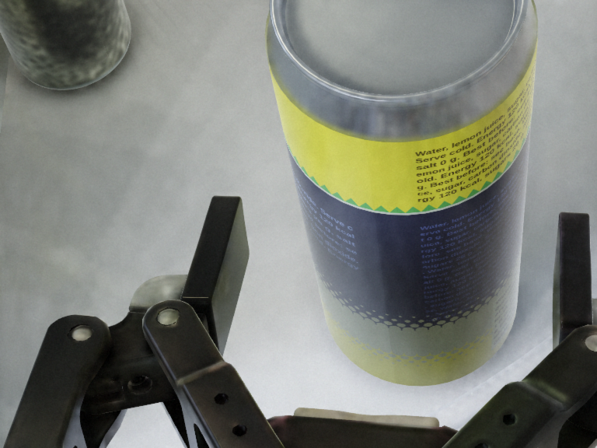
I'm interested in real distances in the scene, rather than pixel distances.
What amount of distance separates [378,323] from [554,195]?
0.311 ft

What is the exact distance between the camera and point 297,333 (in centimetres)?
38.9

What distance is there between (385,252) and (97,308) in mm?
132

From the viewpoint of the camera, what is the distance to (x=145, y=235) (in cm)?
41.1

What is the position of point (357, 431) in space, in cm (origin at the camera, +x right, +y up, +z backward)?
(1.2, -4.1, -25.5)

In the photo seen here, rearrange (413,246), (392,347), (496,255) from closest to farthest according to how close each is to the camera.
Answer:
(413,246) < (496,255) < (392,347)

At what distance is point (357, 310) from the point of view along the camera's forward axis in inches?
13.21

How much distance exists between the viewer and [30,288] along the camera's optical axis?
0.41 metres

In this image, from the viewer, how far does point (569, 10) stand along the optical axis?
0.43 metres

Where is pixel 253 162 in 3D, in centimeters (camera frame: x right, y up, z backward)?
(-1.5, 2.0, -42.0)

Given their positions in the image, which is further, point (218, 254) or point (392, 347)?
point (392, 347)

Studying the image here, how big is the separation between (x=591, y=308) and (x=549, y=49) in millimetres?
172

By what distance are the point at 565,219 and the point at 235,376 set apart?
0.09 meters

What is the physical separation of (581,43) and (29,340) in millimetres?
203

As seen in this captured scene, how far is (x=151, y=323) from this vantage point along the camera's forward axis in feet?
0.91

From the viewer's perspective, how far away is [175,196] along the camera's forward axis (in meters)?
0.42

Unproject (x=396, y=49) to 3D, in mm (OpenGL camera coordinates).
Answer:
(20, 35, -260)

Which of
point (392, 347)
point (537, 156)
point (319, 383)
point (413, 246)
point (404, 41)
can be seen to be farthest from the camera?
point (537, 156)

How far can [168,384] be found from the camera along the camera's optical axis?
0.931 ft

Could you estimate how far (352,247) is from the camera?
30.3 cm

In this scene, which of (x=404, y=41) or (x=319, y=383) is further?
(x=319, y=383)

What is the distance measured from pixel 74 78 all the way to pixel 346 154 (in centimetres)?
19.2

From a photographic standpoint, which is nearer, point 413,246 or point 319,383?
point 413,246
